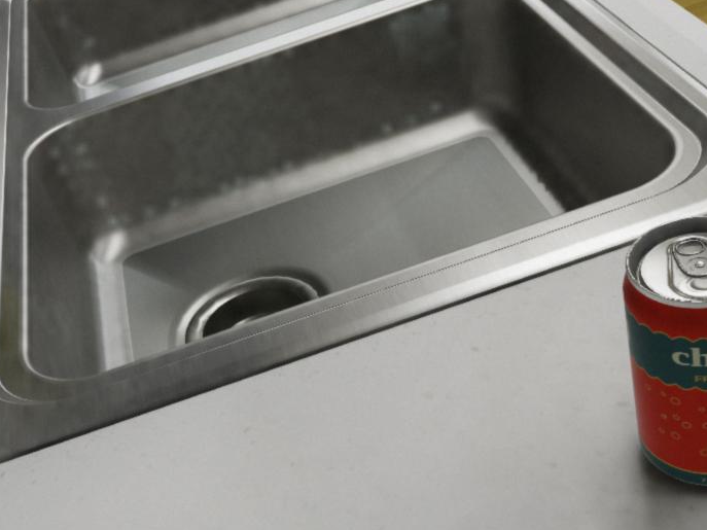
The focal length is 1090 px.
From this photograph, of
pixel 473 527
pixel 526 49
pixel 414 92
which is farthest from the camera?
pixel 414 92

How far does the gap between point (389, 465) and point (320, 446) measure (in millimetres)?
39

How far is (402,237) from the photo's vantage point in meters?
0.872

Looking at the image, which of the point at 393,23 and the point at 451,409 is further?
the point at 393,23

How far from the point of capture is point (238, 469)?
524mm

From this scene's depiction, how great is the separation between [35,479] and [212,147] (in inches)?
17.48

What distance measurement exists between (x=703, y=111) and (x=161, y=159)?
459 mm

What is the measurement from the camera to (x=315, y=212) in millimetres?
928

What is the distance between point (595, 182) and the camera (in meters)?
0.826

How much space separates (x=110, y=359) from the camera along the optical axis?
0.817 metres

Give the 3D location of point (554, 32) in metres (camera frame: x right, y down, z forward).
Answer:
(0.149, -0.173, 0.823)

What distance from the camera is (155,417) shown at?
0.569 meters

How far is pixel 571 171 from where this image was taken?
86.1 centimetres

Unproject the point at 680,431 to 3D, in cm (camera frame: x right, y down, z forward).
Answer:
(12.9, 6.6, 43.6)

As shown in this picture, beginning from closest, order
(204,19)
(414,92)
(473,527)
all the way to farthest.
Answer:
(473,527) → (414,92) → (204,19)

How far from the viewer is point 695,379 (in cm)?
41.5

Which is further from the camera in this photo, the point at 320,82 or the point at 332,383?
the point at 320,82

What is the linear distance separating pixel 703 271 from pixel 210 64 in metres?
0.591

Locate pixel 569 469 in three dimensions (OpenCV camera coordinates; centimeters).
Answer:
(9.4, 8.9, 47.9)

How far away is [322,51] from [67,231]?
262 mm

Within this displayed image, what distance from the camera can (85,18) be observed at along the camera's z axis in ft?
4.050

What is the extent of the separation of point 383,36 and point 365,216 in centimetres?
15.5
